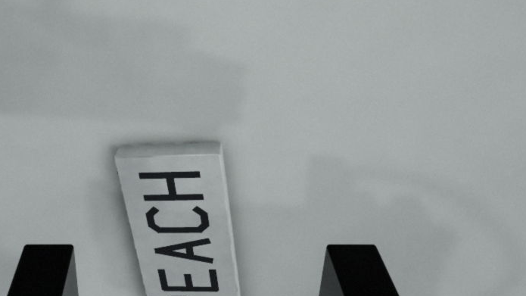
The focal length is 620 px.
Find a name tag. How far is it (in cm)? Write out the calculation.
Pixel: (197, 267)
Opposite edges: (138, 264), (235, 252)
Apparent size = √((235 - 138)² + (264 - 252)²) = 98 px
Actual size ≈ 2.7 cm
Distance from the camera = focal length × actual size / apparent size = 620 × 2.7 / 98 = 17.1 cm
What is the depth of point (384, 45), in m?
0.131
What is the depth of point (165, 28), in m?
0.136
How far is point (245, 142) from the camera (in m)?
0.149
